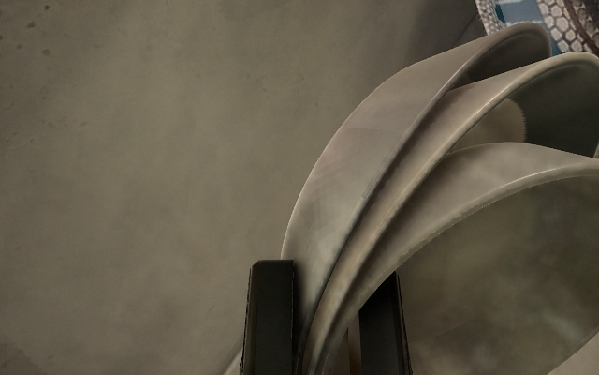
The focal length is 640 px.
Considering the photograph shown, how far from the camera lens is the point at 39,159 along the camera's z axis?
0.348 m

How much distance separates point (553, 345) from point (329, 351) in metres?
0.062

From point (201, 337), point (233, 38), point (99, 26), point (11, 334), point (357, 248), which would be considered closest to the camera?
point (357, 248)

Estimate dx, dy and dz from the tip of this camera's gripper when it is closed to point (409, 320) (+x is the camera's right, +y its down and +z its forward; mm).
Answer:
(20, 9, 20)

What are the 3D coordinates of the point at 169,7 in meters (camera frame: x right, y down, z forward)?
(-0.076, -0.105, 0.374)

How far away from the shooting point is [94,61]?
1.145 feet

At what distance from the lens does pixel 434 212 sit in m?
0.093

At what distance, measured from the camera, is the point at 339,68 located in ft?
1.801

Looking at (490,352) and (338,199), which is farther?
(490,352)

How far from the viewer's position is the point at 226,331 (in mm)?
587

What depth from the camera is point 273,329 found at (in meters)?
0.098

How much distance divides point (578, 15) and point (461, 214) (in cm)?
54.5

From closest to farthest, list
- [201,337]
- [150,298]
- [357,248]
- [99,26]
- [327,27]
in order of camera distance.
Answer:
[357,248]
[99,26]
[150,298]
[327,27]
[201,337]

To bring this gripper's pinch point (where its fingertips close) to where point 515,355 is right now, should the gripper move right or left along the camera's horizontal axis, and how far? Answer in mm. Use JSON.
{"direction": "right", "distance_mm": 43}

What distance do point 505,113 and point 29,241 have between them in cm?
30.9

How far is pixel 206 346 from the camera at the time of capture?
57.1 cm

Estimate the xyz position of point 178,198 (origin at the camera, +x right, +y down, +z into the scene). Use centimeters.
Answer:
(-8.6, 0.8, 45.4)

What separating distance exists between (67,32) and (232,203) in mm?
213

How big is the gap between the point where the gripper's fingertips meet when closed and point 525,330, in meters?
0.052

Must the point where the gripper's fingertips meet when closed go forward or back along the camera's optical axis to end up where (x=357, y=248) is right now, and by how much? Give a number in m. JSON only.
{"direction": "back", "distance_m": 0.025}

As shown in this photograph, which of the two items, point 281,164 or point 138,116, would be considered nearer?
point 138,116

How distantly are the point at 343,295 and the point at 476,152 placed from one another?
33mm

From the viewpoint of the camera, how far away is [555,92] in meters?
0.125

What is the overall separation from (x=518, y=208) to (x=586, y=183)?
1.6 centimetres

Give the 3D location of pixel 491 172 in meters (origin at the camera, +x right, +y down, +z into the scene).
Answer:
(0.029, -0.002, 0.096)

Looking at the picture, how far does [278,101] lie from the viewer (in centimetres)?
49.9

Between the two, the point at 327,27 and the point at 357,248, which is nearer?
the point at 357,248
